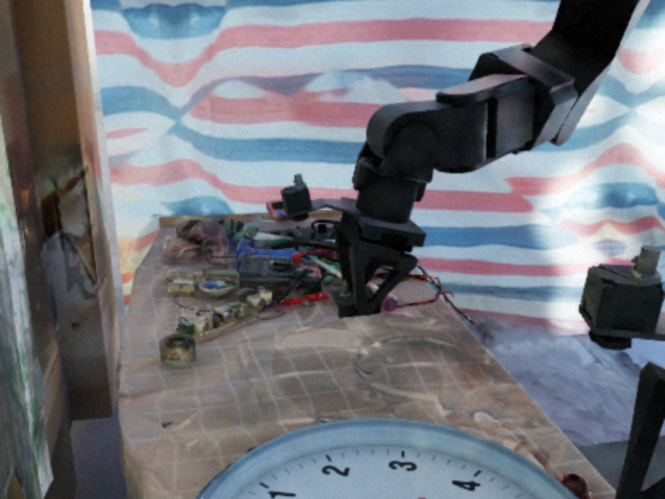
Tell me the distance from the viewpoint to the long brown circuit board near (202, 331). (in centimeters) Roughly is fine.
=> 90
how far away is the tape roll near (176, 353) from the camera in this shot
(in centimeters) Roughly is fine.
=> 82
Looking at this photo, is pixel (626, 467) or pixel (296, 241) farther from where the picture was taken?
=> pixel (296, 241)
